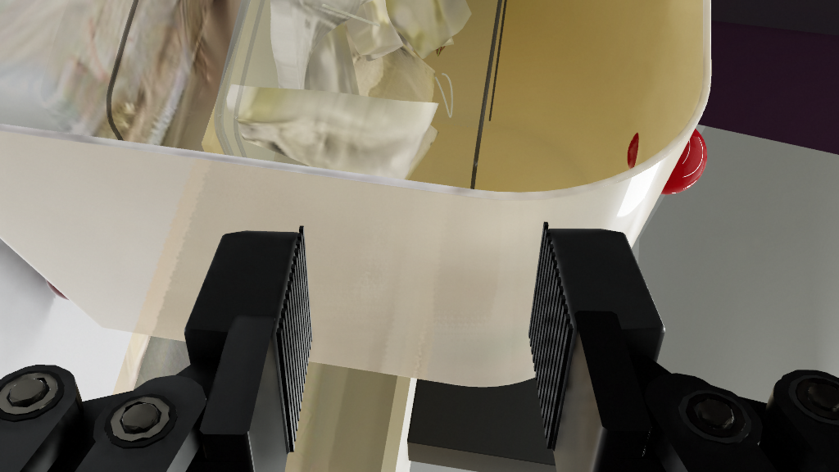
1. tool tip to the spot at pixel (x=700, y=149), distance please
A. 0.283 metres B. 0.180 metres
B
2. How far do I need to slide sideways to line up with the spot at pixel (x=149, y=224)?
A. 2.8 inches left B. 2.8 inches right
A
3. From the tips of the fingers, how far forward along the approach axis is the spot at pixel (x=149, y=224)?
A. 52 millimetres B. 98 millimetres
B
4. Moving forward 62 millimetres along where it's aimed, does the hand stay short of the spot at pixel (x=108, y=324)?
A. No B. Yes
B
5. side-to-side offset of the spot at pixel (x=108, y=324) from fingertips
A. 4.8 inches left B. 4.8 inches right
A
